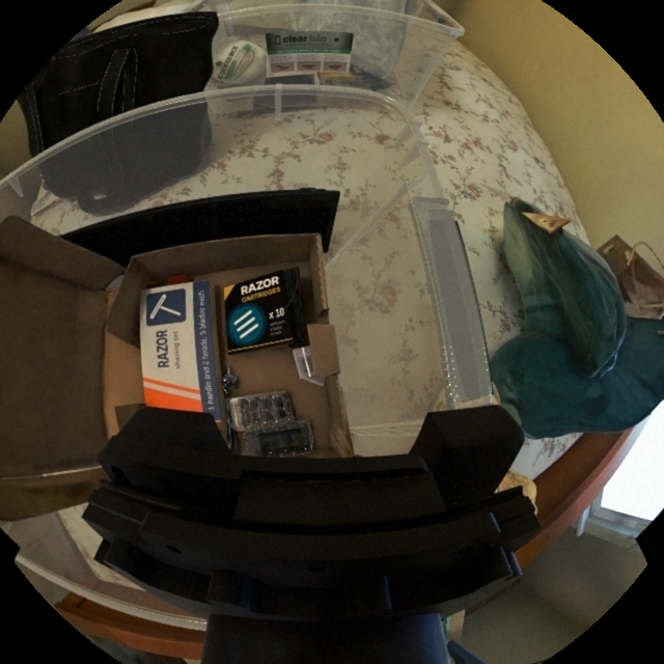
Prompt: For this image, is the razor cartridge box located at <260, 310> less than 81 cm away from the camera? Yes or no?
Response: Yes.

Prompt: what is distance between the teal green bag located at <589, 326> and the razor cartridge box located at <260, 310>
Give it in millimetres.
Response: 389

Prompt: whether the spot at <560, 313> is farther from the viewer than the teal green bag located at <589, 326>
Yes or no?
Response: Yes.

